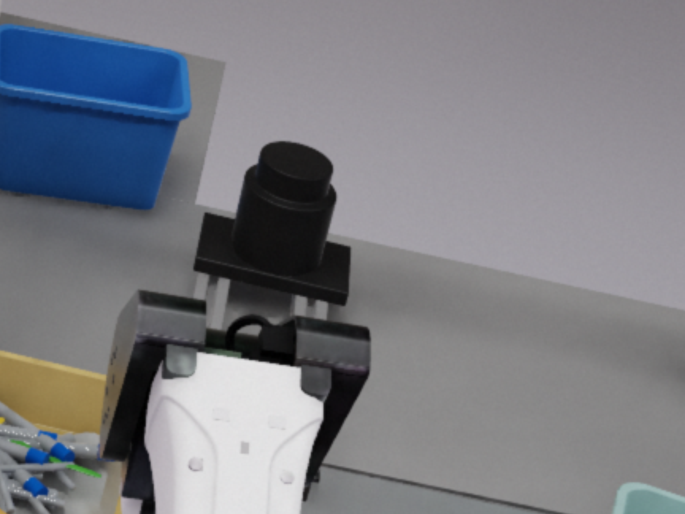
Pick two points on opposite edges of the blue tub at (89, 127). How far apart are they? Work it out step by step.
Actual size: about 16.6 cm
Edges: (72, 199), (96, 38)
Apparent size = sqrt((96 - 72)^2 + (199 - 38)^2) = 163 px
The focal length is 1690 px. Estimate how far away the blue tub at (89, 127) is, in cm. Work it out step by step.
Distance = focal length * actual size / apparent size = 1690 * 16.6 / 163 = 172.1 cm
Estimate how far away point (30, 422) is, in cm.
132.5
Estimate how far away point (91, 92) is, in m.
1.672
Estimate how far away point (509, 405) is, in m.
1.495
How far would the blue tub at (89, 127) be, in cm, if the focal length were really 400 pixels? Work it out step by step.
Distance = focal length * actual size / apparent size = 400 * 16.6 / 163 = 40.7 cm
